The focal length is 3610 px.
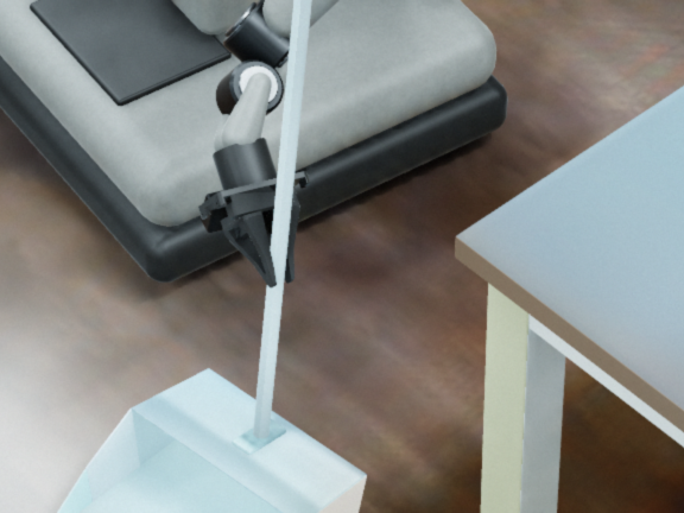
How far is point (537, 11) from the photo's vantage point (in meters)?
4.414

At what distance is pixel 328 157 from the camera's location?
4083mm

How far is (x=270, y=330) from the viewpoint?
3686 millimetres

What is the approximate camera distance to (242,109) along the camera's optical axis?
3.634m

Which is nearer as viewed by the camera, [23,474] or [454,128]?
[23,474]

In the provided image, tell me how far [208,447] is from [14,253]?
466mm

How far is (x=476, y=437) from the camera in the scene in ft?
12.883

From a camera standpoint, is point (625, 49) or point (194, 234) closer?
point (194, 234)

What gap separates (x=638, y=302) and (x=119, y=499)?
0.992 m

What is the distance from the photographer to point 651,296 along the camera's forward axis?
2998 millimetres

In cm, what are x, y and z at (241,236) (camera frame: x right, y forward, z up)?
(-10.2, 365.4, 2.0)

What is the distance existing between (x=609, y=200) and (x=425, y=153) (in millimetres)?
1077

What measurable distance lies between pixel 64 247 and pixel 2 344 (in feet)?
0.538

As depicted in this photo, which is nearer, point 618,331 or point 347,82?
point 618,331

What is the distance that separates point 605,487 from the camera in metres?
3.878

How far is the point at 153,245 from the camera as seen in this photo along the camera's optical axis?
3.993m

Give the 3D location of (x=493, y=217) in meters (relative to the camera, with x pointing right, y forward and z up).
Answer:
(0.128, 3.060, 0.033)
